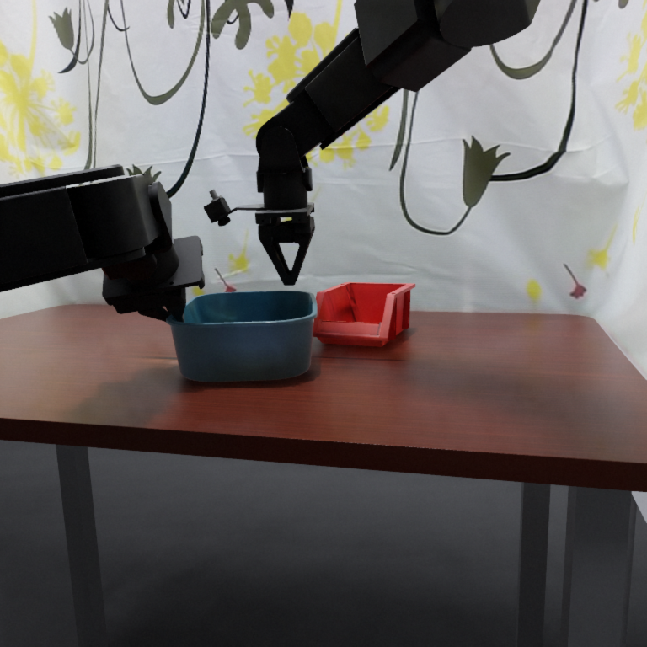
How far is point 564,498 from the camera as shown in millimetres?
1918

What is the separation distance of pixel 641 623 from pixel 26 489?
6.130 feet

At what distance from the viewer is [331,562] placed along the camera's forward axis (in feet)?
5.259

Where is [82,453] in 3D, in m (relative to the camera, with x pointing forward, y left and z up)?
(1.185, 0.472, -0.254)

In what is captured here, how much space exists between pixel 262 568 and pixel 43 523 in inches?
29.06

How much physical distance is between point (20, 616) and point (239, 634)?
53.0 cm

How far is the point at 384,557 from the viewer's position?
5.315 ft

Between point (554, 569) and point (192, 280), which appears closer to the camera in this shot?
point (192, 280)

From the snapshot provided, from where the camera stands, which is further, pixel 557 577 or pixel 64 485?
pixel 557 577

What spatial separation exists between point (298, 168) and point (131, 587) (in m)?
1.237

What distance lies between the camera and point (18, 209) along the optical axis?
17.73 inches

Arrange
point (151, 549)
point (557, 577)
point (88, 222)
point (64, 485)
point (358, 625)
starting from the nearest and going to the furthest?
point (88, 222), point (64, 485), point (358, 625), point (557, 577), point (151, 549)

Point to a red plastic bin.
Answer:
[364,306]

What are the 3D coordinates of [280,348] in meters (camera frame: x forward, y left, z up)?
(0.636, 0.045, -0.026)

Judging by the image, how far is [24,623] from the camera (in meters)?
1.391

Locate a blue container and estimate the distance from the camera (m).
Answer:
(277, 318), 0.858 m

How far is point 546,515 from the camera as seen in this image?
0.963 metres

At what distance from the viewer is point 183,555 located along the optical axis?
165.1cm

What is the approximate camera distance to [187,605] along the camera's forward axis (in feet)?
4.733
